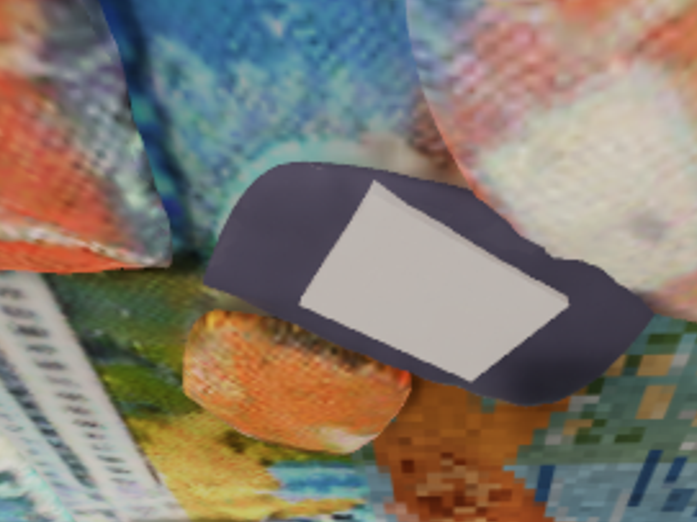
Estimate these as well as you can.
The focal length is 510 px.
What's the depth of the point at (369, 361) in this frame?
That's 7.4 centimeters.
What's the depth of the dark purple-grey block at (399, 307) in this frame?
That's 6.3 centimeters.
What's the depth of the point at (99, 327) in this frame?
That's 8.2 centimeters.
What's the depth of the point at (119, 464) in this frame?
That's 10.9 centimeters.
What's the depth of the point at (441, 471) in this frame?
That's 10.0 centimeters.
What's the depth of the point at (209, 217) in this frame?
That's 6.6 centimeters.
